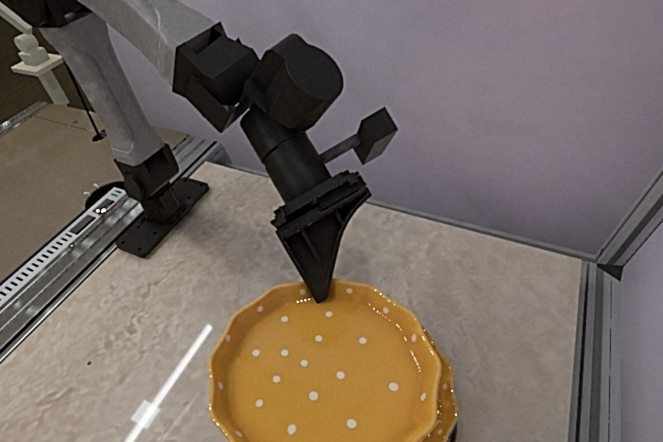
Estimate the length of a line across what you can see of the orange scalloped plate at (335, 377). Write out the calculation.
Real size ≈ 18.7 cm
Edges: (209, 385), (438, 385)
Size in pixels = 438 − 209 = 229 px
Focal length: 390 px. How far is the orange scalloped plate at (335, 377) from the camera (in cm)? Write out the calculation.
Depth = focal length × real size ÷ size in pixels = 390 × 18.7 ÷ 229 = 31.8 cm
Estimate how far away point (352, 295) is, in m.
0.396
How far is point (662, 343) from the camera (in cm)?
43.9
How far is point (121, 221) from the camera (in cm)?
74.2
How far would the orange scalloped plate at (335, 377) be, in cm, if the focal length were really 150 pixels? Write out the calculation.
Depth = focal length × real size ÷ size in pixels = 150 × 18.7 ÷ 229 = 12.2 cm
